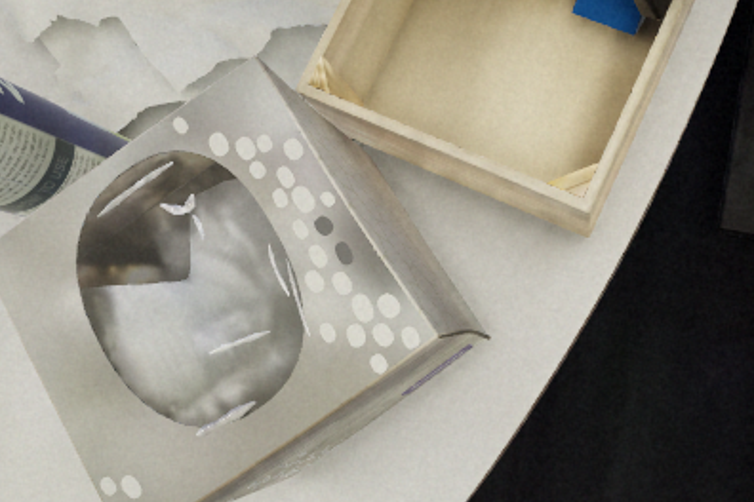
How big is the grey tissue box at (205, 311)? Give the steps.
Actual span ≈ 14.1 cm
Opposite edges: (57, 412), (390, 186)
Apparent span = √((390 − 57)² + (412 − 186)²) = 402 px
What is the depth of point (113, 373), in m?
0.23
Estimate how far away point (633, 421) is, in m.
1.04
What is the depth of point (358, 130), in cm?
34.3
